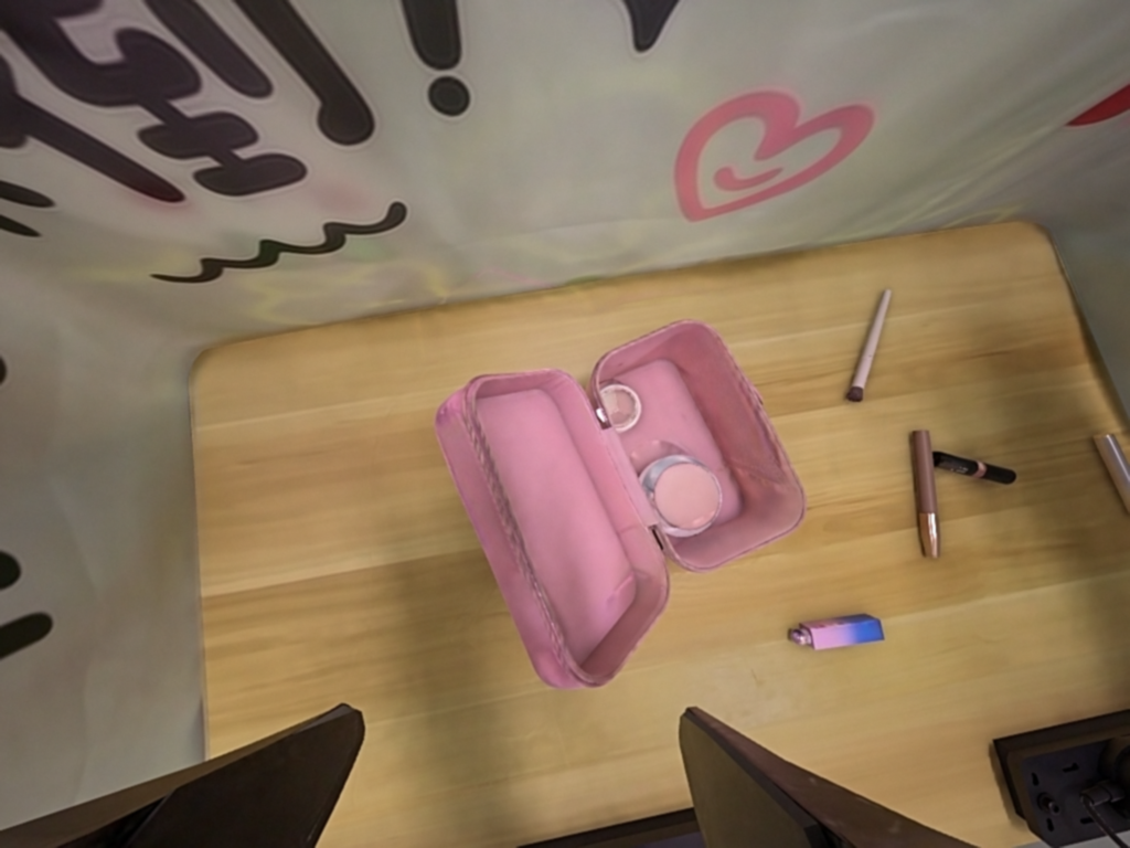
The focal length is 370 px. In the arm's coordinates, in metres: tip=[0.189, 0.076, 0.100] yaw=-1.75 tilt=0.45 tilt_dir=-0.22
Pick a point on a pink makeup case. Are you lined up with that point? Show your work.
Pink makeup case: pixel (589, 611)
Spot straight below the gripper: (537, 592)
Error right in the image ≈ 0.033 m
Error up in the image ≈ -0.027 m
Image right, in the arm's axes = (cos(yaw), sin(yaw)) = (cos(-1.75), sin(-1.75)) = (-0.178, -0.984)
Image up, in the arm's axes = (-sin(yaw), cos(yaw)) = (0.984, -0.178)
Move = error right × image right + error up × image up = 0.033 × (-0.178, -0.984) + (-0.027) × (0.984, -0.178) = (-0.032, -0.028) m
Goal = tip + move = (0.189, 0.076) + (-0.032, -0.028) = (0.157, 0.048) m
Length of the move = √((-0.032)² + (-0.028)²) = 0.043 m
Lined up (within 0.02 m)? 0.043 ≥ 0.02, so no
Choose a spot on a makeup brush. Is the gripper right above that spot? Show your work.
Makeup brush: pixel (851, 395)
Spot straight below the gripper: (537, 592)
Error right in the image ≈ 0.323 m
Error up in the image ≈ 0.151 m
Image right, in the arm's axes = (cos(yaw), sin(yaw)) = (cos(-1.75), sin(-1.75)) = (-0.178, -0.984)
Image up, in the arm's axes = (-sin(yaw), cos(yaw)) = (0.984, -0.178)
Move = error right × image right + error up × image up = 0.323 × (-0.178, -0.984) + 0.151 × (0.984, -0.178) = (0.091, -0.345) m
Goal = tip + move = (0.189, 0.076) + (0.091, -0.345) = (0.280, -0.269) m
Length of the move = √(0.091² + (-0.345)²) = 0.357 m
Lined up (within 0.02 m)? 0.357 ≥ 0.02, so no
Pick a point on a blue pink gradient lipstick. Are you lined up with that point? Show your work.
Blue pink gradient lipstick: pixel (829, 628)
Spot straight below the gripper: (537, 592)
Error right in the image ≈ 0.268 m
Error up in the image ≈ -0.076 m
Image right, in the arm's axes = (cos(yaw), sin(yaw)) = (cos(-1.75), sin(-1.75)) = (-0.178, -0.984)
Image up, in the arm's axes = (-sin(yaw), cos(yaw)) = (0.984, -0.178)
Move = error right × image right + error up × image up = 0.268 × (-0.178, -0.984) + (-0.076) × (0.984, -0.178) = (-0.122, -0.250) m
Goal = tip + move = (0.189, 0.076) + (-0.122, -0.250) = (0.067, -0.174) m
Length of the move = √((-0.122)² + (-0.250)²) = 0.278 m
Lined up (within 0.02 m)? 0.278 ≥ 0.02, so no
